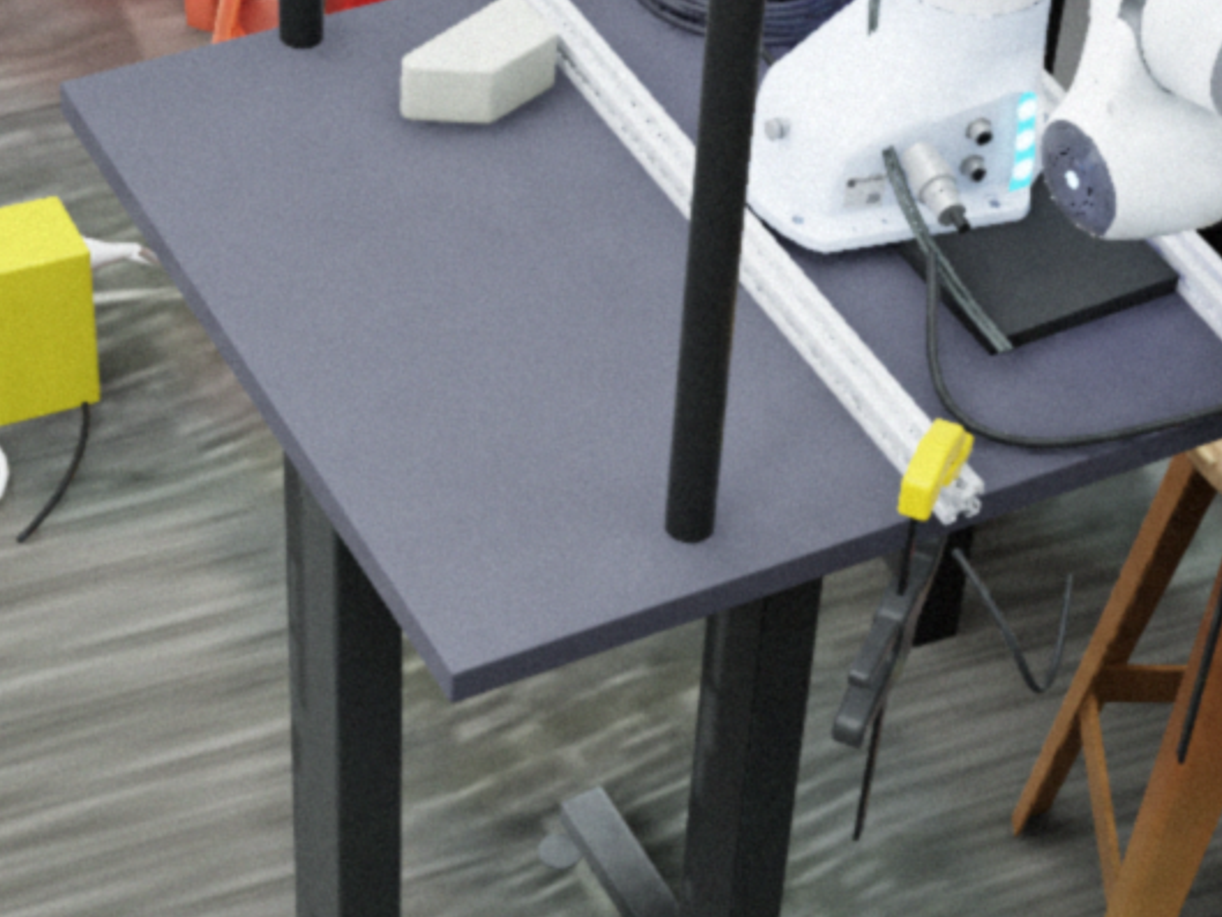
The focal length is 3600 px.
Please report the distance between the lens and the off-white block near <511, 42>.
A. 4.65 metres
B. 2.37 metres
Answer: B
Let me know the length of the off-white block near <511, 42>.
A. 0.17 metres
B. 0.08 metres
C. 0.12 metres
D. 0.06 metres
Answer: C
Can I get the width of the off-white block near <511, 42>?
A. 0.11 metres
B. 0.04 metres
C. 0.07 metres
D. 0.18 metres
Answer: C
